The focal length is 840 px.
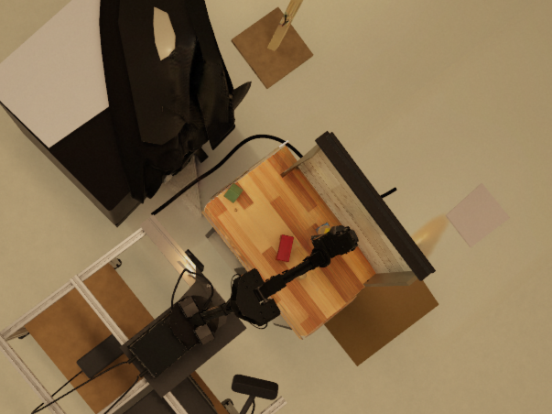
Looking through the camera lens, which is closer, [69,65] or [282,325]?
[69,65]

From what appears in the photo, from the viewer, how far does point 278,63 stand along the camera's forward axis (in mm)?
2590

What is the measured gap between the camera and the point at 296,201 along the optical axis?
79.70 inches

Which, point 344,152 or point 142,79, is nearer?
point 344,152

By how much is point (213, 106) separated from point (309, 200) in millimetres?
315

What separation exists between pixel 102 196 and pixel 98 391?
22.97 inches

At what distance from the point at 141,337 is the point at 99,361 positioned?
1.395ft

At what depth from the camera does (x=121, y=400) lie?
193.8 centimetres

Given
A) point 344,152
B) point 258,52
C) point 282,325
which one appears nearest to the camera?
point 344,152

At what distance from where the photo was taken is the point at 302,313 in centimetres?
200.0

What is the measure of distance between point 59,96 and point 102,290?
559 millimetres

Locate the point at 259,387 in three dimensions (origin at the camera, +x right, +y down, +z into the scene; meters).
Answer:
(-0.032, 0.344, 1.589)

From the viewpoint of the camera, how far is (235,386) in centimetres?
159.2

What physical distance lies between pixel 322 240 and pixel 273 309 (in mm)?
204

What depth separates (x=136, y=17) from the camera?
6.640ft

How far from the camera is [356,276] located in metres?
2.029

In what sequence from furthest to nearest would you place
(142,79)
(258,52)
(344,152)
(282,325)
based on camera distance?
(258,52)
(282,325)
(142,79)
(344,152)

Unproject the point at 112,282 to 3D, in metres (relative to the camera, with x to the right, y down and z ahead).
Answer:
(-0.443, 0.205, 2.302)

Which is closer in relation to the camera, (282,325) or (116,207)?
(116,207)

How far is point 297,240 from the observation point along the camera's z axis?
2.016m

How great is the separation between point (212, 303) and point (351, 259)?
1.234ft

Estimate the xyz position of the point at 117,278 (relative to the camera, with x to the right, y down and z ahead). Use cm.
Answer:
(-42.8, 19.5, 230.5)

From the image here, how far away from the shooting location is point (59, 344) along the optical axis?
2265 mm
